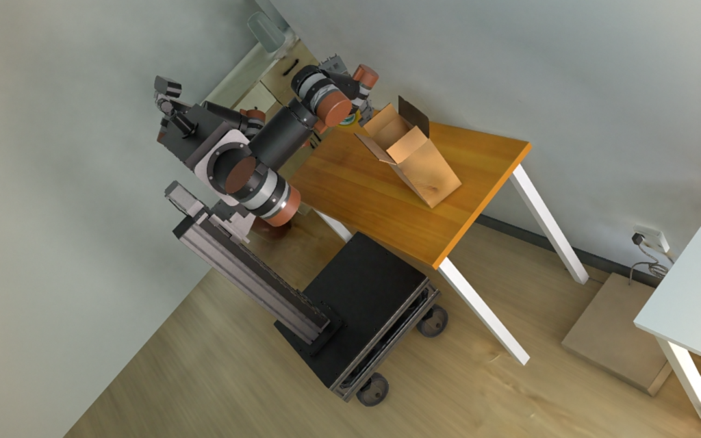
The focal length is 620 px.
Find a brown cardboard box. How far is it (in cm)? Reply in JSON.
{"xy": [408, 134], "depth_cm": 182.5}
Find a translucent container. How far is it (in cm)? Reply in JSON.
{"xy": [272, 39], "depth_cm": 342.5}
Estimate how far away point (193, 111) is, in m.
2.08
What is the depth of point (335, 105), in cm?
152.9
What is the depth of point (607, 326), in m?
2.13
